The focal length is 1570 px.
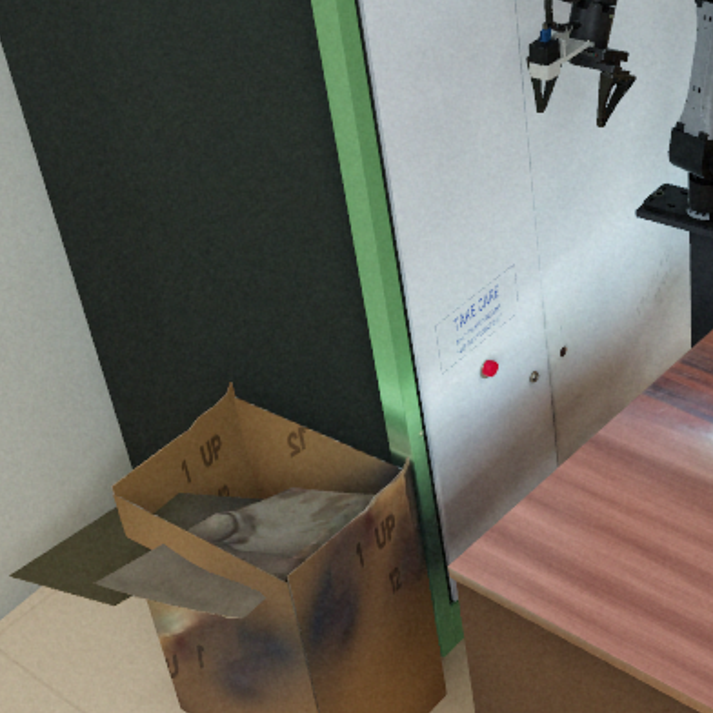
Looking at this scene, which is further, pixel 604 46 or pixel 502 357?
pixel 502 357

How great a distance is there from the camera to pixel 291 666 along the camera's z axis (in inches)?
94.37

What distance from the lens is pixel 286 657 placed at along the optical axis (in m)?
2.392

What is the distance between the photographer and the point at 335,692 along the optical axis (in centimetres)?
244.3

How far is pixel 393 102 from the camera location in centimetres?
211.1

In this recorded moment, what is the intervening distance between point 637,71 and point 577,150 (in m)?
0.179

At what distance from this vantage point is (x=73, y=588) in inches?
96.50

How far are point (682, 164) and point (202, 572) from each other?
949mm

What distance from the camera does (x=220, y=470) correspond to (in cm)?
267.1

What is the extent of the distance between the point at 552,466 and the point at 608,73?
2.905ft

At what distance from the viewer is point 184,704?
2.761 metres

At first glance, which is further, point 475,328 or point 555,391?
point 555,391

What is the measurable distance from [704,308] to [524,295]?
285 mm

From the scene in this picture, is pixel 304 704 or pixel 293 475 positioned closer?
pixel 304 704

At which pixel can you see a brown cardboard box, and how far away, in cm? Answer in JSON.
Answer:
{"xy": [262, 653], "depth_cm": 243.9}

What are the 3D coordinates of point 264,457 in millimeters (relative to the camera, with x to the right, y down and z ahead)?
(-158, 173, 2682)

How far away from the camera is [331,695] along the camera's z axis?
2438mm

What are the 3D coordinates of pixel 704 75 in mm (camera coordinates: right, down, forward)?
(496, -400, 2268)
